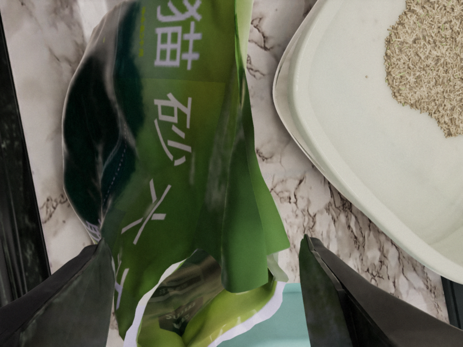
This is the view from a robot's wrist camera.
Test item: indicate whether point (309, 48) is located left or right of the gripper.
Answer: right
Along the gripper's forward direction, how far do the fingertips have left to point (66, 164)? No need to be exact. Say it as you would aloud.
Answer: eighteen centimetres
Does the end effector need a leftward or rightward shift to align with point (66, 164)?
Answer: left
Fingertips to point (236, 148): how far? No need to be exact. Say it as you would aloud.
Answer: three centimetres
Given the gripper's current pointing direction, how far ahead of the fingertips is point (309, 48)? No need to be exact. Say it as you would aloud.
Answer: twenty-five centimetres
